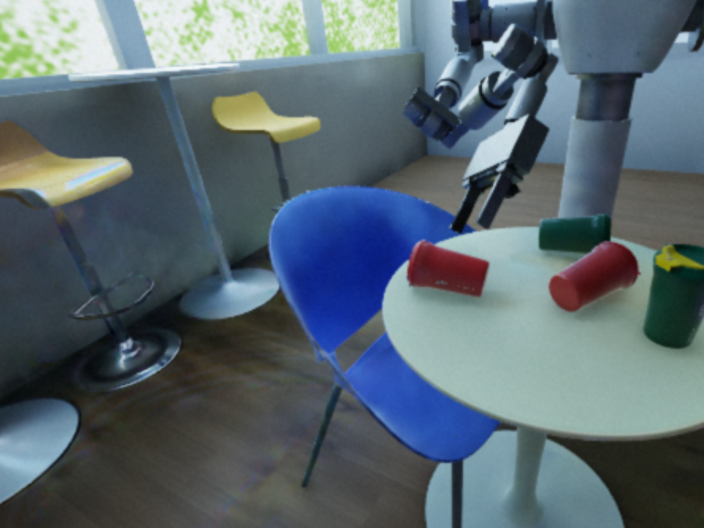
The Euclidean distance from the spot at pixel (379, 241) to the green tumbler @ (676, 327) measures 72 centimetres.
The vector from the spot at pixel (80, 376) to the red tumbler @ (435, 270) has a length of 166 centimetres.
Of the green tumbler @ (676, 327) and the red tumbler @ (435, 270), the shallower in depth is the green tumbler.
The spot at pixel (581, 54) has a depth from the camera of 96 centimetres.
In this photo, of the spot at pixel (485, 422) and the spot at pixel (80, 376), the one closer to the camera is the spot at pixel (485, 422).
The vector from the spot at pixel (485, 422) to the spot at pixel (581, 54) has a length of 92 centimetres.
